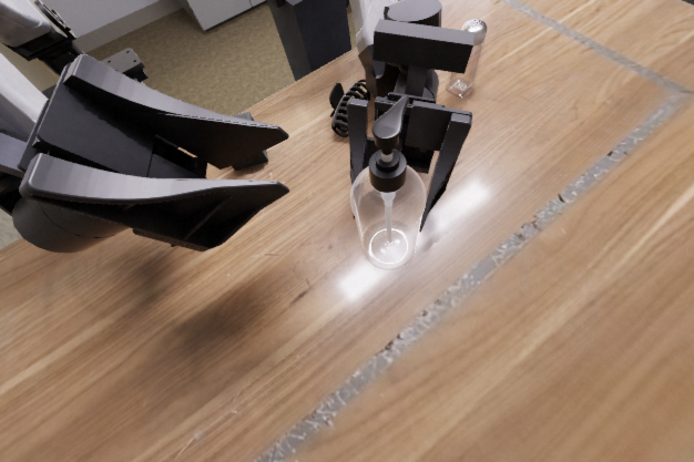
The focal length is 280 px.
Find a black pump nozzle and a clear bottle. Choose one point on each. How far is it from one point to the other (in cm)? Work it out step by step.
Black pump nozzle: at (383, 174), depth ≈ 21.3 cm
Clear bottle: at (376, 219), depth ≈ 24.0 cm
Gap across the image ≈ 3.3 cm
Depth gap = 24.0 - 21.3 = 2.7 cm
Total distance = √(gap across the image² + depth gap²) = √(3.3² + 2.7²) = 4.3 cm
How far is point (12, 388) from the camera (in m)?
0.337
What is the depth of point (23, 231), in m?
0.213
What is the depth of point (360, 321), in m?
0.337
